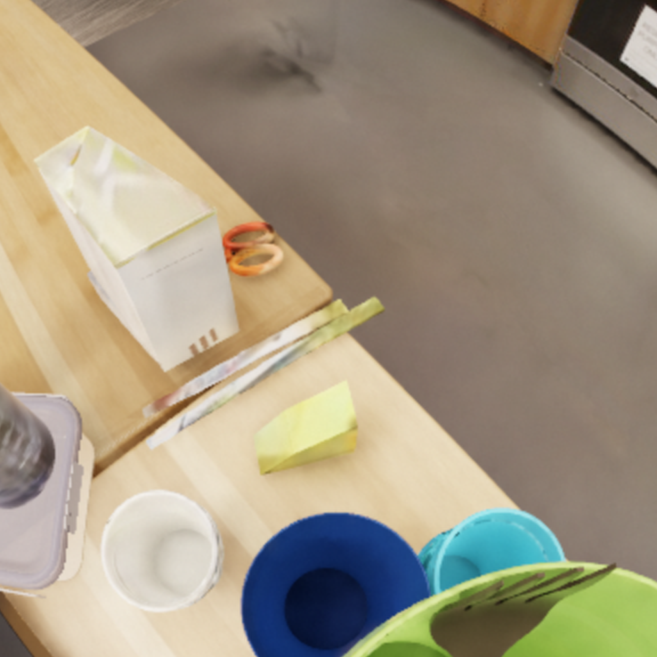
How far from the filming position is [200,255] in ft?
1.241

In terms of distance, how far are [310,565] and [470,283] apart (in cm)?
148.8

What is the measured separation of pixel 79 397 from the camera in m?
0.500

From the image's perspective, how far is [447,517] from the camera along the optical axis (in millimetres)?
459

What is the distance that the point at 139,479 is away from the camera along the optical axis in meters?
0.464

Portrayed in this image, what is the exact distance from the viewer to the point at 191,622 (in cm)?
40.7

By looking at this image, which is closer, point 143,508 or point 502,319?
point 143,508

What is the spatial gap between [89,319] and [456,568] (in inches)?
16.56

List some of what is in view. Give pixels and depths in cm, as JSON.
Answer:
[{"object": "yellow wedge block", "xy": [307, 433], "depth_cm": 43.5}, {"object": "white box", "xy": [127, 205], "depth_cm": 35.2}]

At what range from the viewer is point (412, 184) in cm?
193.3

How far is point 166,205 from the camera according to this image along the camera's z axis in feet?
1.151

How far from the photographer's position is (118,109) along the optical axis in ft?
2.312

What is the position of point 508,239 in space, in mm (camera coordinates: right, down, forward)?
(613, -308, 1839)

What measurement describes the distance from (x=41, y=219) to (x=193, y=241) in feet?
1.179

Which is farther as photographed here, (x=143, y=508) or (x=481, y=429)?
(x=481, y=429)

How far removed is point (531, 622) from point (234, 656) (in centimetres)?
37.8

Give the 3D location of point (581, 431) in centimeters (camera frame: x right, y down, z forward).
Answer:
(74.7, 29.3, 152.1)

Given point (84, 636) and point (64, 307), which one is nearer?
point (84, 636)
